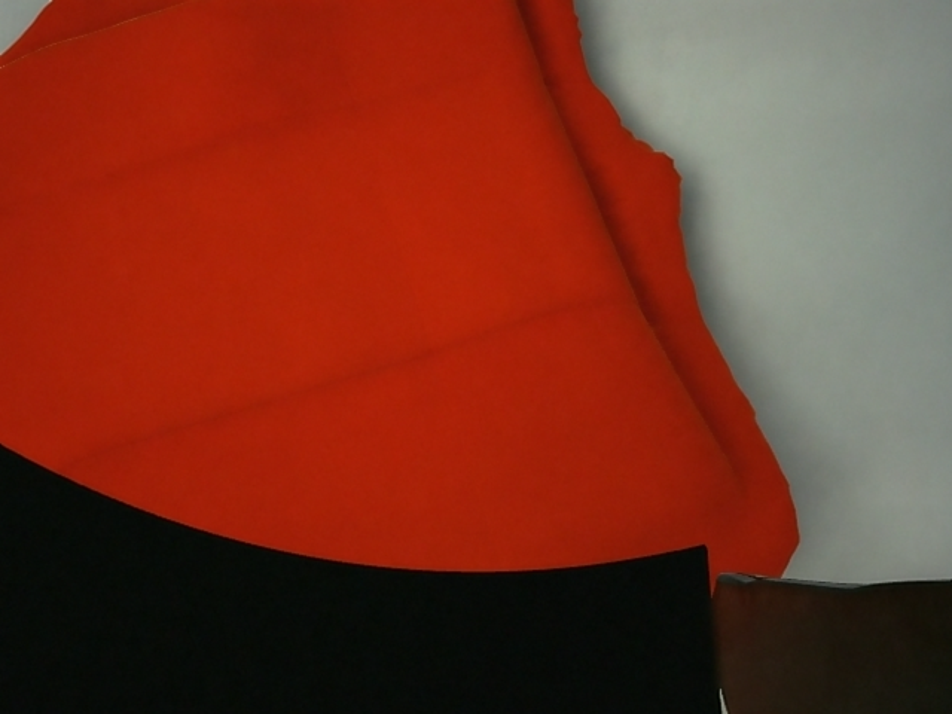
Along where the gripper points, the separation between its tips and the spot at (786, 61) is 27.1 cm.
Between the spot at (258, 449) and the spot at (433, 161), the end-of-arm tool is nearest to the spot at (258, 449).
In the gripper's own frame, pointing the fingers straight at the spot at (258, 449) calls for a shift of 5.9 cm left and 7.0 cm down.
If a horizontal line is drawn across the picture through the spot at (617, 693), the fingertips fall above it.
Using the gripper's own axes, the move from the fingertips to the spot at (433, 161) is 1.4 cm left, 1.7 cm down and 19.5 cm forward.
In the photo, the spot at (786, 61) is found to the right of the gripper.
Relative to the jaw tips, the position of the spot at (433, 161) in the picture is higher.
